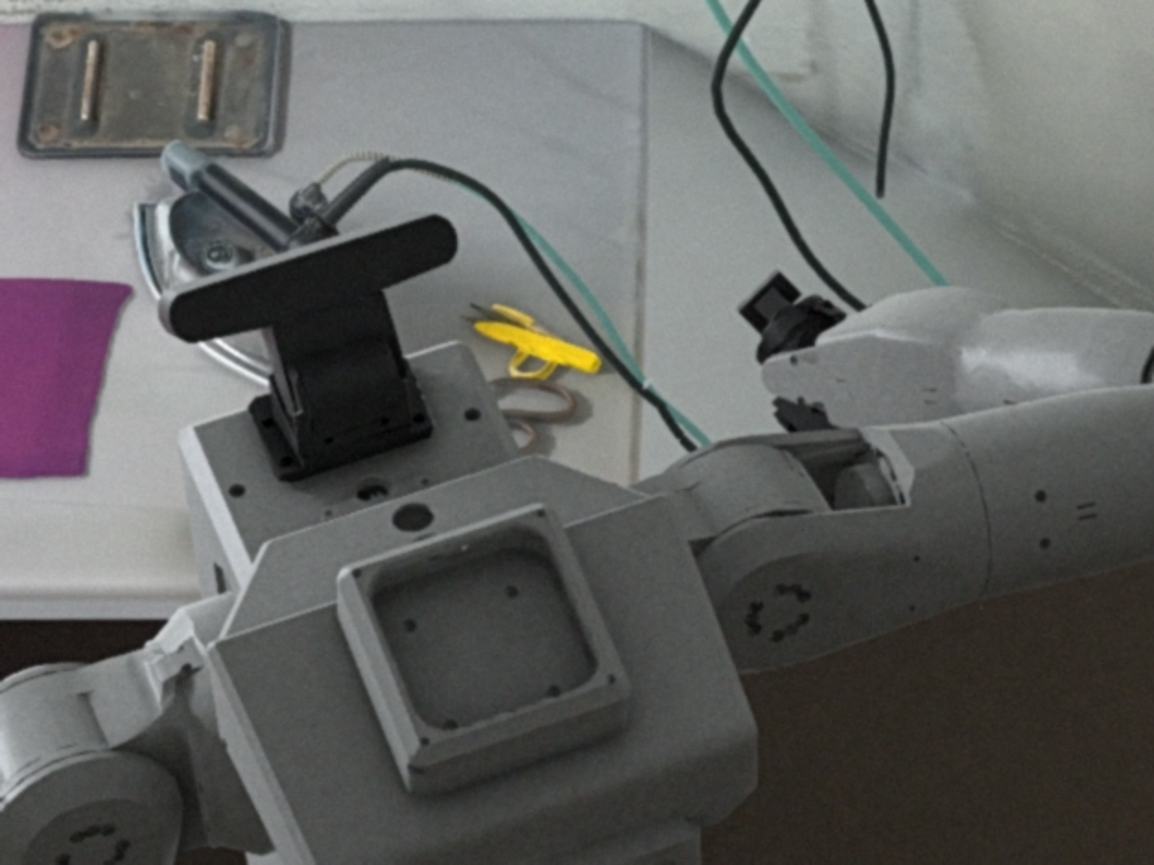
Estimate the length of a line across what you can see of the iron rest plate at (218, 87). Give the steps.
Actual size ~ 21.9 cm
Edge pixels: (22, 89), (278, 89)
Size in the image = 278 - 22 = 256 px
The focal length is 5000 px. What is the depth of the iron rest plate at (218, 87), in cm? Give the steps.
Distance from the camera = focal length * actual size / size in the image = 5000 * 21.9 / 256 = 427.7 cm
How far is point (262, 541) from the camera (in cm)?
290.4
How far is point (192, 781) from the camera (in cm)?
293.3
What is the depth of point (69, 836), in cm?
289.3
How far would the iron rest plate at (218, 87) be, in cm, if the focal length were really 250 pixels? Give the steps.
Distance from the camera = focal length * actual size / size in the image = 250 * 21.9 / 256 = 21.4 cm
